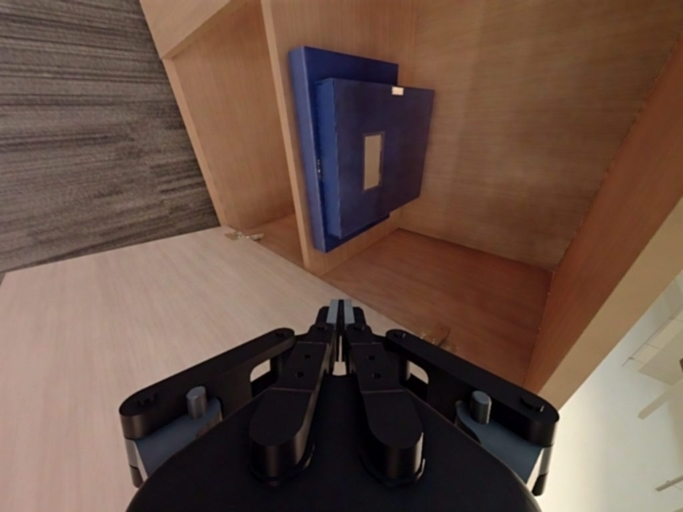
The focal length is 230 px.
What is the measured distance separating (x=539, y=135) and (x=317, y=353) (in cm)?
58.0

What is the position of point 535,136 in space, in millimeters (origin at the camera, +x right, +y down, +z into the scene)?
(370, -228, 434)

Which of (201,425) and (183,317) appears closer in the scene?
(201,425)

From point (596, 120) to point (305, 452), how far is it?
603 millimetres

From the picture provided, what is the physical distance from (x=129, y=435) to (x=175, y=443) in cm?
1.3

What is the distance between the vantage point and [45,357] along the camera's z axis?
29.0 centimetres

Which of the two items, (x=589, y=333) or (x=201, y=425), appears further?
(x=589, y=333)

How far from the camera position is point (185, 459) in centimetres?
5.1

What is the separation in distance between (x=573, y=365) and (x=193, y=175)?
0.883m

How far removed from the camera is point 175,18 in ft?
1.336

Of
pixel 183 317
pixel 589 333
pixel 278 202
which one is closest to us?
pixel 589 333

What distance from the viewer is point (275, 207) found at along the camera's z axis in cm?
85.0

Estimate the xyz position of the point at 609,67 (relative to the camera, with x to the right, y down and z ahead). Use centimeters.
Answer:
(40.9, -28.8, 34.8)

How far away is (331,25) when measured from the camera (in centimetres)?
35.4

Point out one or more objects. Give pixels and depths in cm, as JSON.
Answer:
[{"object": "blue folder", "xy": [386, 147], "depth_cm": 43.1}]

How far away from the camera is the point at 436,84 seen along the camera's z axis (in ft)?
1.667

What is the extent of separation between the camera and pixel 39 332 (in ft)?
1.073

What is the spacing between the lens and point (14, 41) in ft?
1.386
